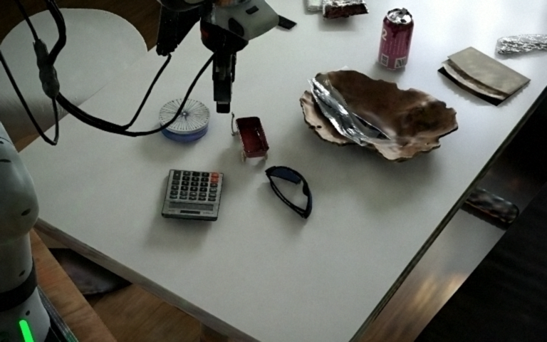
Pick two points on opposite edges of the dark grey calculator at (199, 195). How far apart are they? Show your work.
Real size: about 10.2 cm
Edge pixels: (166, 193), (220, 197)
Size in the image = sqrt((220 - 166)^2 + (197 - 193)^2) = 54 px
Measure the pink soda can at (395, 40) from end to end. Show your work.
Real size: about 13.0 cm
Edge pixels: (391, 69), (400, 8)
Size in the image = sqrt((400 - 391)^2 + (69 - 8)^2) = 62 px
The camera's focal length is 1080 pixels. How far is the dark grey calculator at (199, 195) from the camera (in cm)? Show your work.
Depth = focal length * real size / size in the image = 1080 * 10.2 / 54 = 204.0 cm
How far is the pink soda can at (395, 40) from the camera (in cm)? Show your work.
Depth = focal length * real size / size in the image = 1080 * 13.0 / 62 = 226.5 cm
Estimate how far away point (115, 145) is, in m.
2.11
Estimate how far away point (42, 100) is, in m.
2.51
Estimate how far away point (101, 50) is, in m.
2.64
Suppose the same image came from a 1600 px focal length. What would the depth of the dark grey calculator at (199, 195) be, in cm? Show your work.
Depth = focal length * real size / size in the image = 1600 * 10.2 / 54 = 302.2 cm
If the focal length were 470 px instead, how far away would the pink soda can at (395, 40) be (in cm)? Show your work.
Depth = focal length * real size / size in the image = 470 * 13.0 / 62 = 98.5 cm
